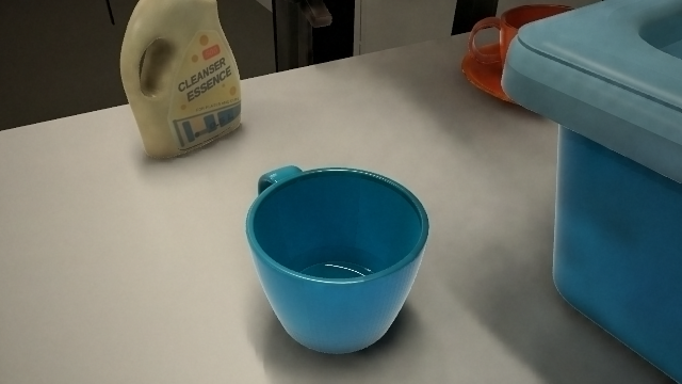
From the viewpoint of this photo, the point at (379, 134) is three hundred millimetres away.
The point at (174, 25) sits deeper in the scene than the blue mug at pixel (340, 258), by thirty-six millimetres.
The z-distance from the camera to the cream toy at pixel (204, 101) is two hundred seventy-five millimetres.
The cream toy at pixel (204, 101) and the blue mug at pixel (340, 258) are one hundred nineteen millimetres apart.
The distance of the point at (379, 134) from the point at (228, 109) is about eighty-four millimetres.
